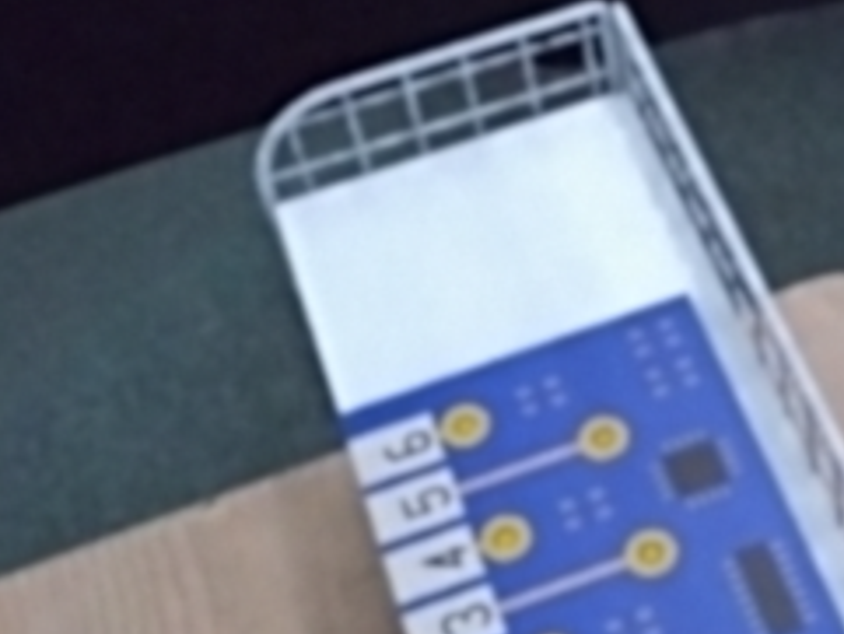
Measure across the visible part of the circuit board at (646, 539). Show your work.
True size ≈ 13.8 cm
Endpoints: (406, 632), (780, 488)
Apparent size = √((780 - 406)² + (632 - 488)²) = 401 px
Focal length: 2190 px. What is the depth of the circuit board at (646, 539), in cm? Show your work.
Distance from the camera = focal length × true size / apparent size = 2190 × 13.8 / 401 = 75.4 cm
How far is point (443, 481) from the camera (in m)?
0.785
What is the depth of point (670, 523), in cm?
76.2
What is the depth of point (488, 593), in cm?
75.2
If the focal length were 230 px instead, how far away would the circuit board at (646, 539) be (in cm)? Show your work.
Distance from the camera = focal length × true size / apparent size = 230 × 13.8 / 401 = 7.9 cm
